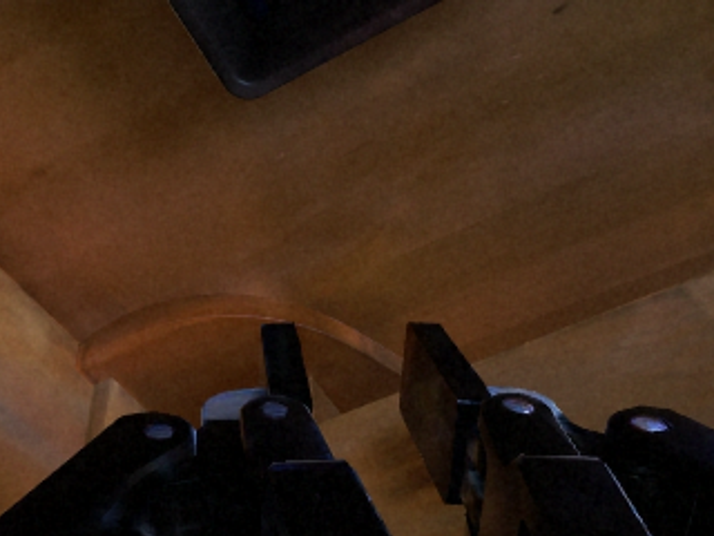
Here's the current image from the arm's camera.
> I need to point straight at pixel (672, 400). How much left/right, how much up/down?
In its own frame, the gripper should go toward pixel (672, 400) by 95 mm right and 27 mm down.
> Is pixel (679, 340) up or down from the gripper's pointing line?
In the gripper's frame, pointing straight at pixel (679, 340) requires the gripper to move down.
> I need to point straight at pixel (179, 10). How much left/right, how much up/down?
In its own frame, the gripper should go toward pixel (179, 10) by 38 mm left and 70 mm up.
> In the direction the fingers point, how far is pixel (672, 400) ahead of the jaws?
Counting only the direction the gripper points, pixel (672, 400) is ahead of the jaw tips by 31 mm.
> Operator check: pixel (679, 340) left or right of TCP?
With respect to the fingers, pixel (679, 340) is located on the right.
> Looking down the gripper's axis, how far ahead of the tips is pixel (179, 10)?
Along where the gripper points, the separation between its tips and pixel (179, 10) is 148 mm.
